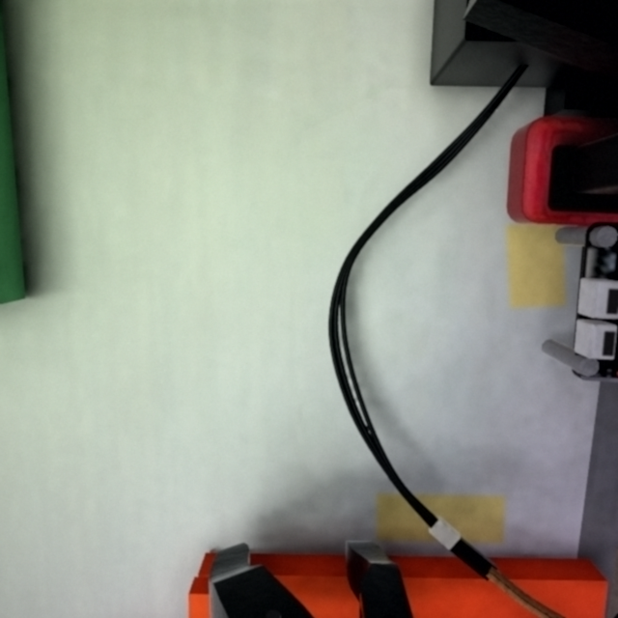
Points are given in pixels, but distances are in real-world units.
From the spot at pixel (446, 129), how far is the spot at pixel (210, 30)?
Roughly 73 millimeters in a straight line.
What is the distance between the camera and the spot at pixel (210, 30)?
134 millimeters from the camera.
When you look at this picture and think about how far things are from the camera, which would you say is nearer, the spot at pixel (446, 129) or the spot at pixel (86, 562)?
The closer one is the spot at pixel (446, 129).
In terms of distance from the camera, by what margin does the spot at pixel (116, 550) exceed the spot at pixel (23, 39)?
Around 26 millimeters deeper.
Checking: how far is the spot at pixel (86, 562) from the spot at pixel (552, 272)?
That's roughly 181 millimeters.
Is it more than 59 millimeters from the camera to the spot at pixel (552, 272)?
Yes.
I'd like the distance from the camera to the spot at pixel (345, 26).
Depth: 133 millimeters.
